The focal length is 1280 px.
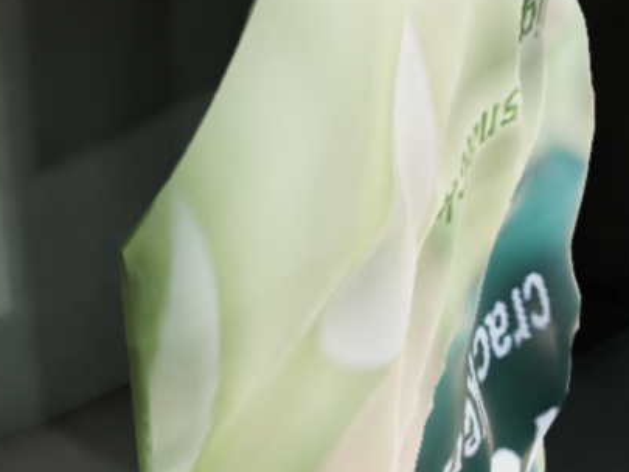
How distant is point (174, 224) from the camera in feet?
0.240

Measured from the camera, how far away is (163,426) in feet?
0.275

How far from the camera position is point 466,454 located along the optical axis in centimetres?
19.5

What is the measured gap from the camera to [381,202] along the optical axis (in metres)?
0.102

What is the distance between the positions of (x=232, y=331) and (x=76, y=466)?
1.395 feet

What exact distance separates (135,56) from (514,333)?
27.2cm

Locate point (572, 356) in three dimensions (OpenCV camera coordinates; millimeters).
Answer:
(115, 54, 580)

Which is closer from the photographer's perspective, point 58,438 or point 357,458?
point 357,458

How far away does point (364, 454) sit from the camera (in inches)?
5.00

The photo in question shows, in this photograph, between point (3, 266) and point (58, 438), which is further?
point (58, 438)

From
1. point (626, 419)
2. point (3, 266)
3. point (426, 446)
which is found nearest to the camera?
point (426, 446)

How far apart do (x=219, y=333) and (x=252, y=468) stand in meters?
0.033

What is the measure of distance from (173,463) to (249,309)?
0.57 inches

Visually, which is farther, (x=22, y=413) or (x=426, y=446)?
(x=22, y=413)

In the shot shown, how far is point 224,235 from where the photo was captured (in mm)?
77

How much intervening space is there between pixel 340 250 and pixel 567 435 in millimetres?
488

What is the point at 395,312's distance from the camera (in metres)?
0.116

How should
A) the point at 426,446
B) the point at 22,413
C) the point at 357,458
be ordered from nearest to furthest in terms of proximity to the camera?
the point at 357,458, the point at 426,446, the point at 22,413

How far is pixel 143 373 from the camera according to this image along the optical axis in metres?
0.077

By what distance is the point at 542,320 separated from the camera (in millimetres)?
213

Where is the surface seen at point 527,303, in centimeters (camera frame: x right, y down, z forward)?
(3.5, 1.1, 21.2)

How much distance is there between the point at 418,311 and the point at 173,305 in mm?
81

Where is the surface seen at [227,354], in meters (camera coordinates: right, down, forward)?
(-0.006, 0.008, 0.083)
